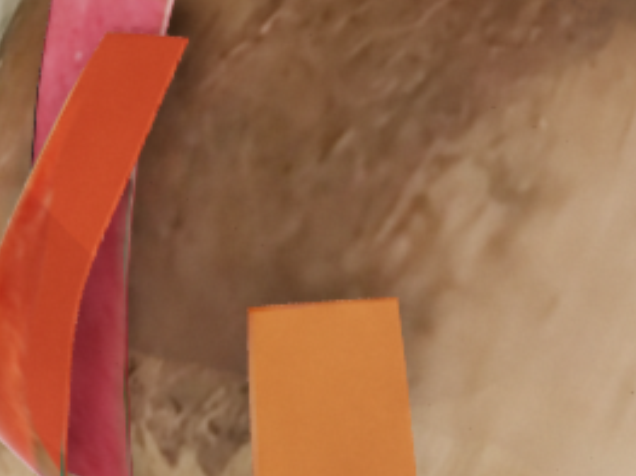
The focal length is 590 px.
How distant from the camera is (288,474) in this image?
0.327ft

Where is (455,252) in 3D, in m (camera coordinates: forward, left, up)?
(0.136, -0.033, -0.003)

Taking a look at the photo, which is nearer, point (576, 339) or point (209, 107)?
point (576, 339)

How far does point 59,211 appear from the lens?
0.463ft

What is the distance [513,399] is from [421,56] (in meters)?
0.087

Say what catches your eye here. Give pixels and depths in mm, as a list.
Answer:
- orange-red strip (119, 114): 143 mm

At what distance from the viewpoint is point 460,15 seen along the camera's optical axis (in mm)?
135

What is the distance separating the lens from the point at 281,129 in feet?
0.482

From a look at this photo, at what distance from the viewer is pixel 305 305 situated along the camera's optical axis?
0.342 feet

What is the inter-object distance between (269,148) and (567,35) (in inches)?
3.15

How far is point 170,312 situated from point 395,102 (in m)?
0.081

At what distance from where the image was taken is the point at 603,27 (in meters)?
0.126

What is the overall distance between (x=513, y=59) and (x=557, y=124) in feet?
0.063

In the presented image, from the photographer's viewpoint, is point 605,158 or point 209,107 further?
point 209,107

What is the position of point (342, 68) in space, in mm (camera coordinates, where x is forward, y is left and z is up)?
(143, -6, 42)

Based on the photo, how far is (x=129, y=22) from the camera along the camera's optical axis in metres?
0.152

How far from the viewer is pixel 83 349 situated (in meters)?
0.160
